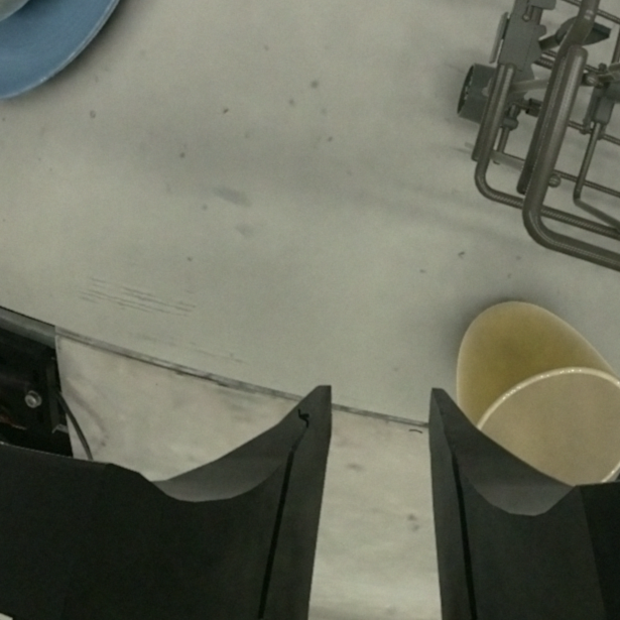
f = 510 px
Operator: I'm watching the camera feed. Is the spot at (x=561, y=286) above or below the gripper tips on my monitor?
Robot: Above
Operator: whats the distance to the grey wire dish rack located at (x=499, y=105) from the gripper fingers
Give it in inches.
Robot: 4.0 inches
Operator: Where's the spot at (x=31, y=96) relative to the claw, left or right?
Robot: Left
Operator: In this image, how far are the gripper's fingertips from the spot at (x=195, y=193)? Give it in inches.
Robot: 7.4 inches
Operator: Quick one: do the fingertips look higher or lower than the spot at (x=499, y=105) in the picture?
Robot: Lower
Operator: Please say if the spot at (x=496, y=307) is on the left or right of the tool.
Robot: Right
